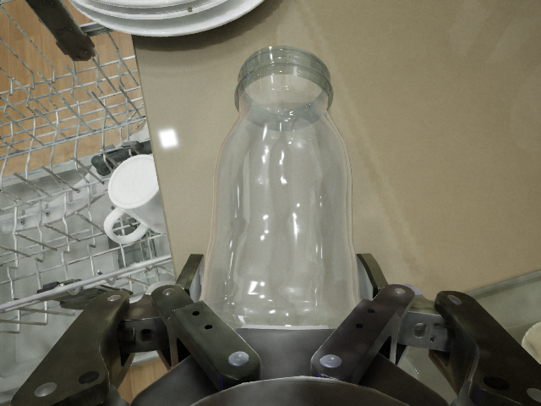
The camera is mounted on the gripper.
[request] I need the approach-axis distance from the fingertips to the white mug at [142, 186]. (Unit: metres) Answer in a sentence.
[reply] Looking down the gripper's axis, the fingertips are behind the white mug at [142, 186] by 0.290 metres.
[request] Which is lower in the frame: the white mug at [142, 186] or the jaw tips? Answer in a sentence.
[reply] In the frame, the jaw tips appear lower than the white mug at [142, 186].
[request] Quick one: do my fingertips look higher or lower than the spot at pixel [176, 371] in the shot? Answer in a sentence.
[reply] In the shot, the fingertips appear higher than the spot at pixel [176, 371].
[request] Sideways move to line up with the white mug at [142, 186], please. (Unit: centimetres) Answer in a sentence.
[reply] In the left-right direction, the white mug at [142, 186] is displaced from the claw by 17.3 centimetres to the left.
